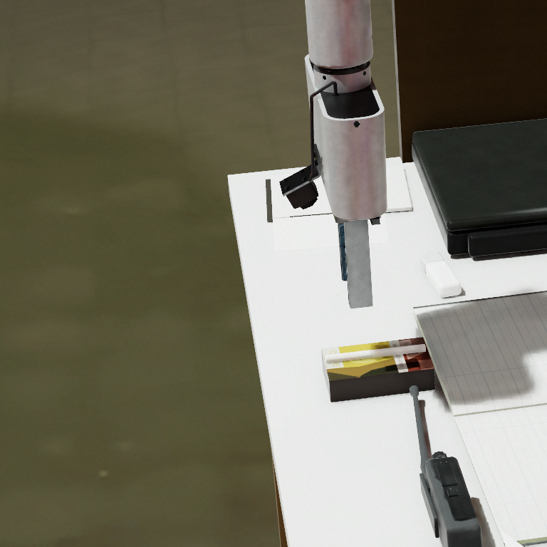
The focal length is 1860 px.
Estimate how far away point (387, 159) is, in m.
2.079
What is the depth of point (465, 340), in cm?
166.8
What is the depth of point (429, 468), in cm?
143.3
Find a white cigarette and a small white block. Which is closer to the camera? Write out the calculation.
White cigarette: at (407, 350), depth ≈ 162.7 cm
Small white block: at (439, 266), depth ≈ 180.0 cm
Compare the depths: 162.7 < 180.0
Answer: white cigarette
